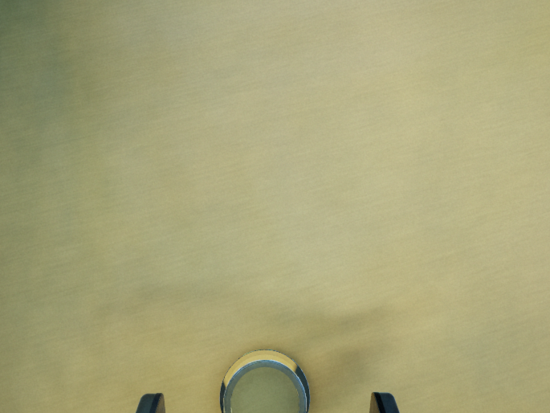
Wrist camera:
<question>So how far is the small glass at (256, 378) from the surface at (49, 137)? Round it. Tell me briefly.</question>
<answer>That's roughly 0.21 m.</answer>
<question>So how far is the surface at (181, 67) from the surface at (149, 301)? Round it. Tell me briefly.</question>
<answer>That's roughly 0.16 m.</answer>
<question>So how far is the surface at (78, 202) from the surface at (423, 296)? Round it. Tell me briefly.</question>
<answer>That's roughly 0.22 m.</answer>
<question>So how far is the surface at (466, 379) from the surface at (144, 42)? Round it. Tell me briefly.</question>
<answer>That's roughly 0.30 m.</answer>
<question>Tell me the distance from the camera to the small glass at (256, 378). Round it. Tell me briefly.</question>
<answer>It's about 0.21 m away.</answer>
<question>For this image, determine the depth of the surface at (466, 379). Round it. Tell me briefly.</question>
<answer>0.25 m or so.</answer>
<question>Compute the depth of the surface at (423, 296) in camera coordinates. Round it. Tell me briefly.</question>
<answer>The camera is 0.26 m from the surface at (423, 296).</answer>
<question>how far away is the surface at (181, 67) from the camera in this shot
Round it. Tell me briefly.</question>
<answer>0.31 m from the camera.</answer>
